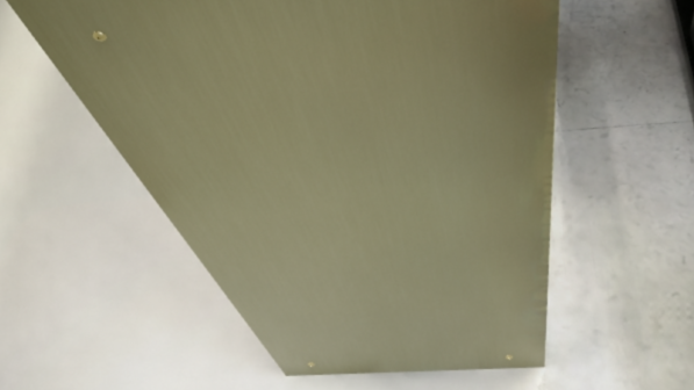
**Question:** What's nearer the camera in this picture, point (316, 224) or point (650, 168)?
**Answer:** Looks like point (316, 224).

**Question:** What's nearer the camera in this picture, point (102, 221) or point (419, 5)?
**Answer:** Looks like point (419, 5).

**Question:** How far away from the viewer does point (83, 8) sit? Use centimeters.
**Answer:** It's 58.0 centimeters away.

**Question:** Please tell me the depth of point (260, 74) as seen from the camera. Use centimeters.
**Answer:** Looks like 63.6 centimeters.

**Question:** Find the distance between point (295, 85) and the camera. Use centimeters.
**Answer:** Depth: 64.5 centimeters.

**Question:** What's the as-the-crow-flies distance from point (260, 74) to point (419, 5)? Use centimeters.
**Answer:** That's roughly 14.2 centimeters.

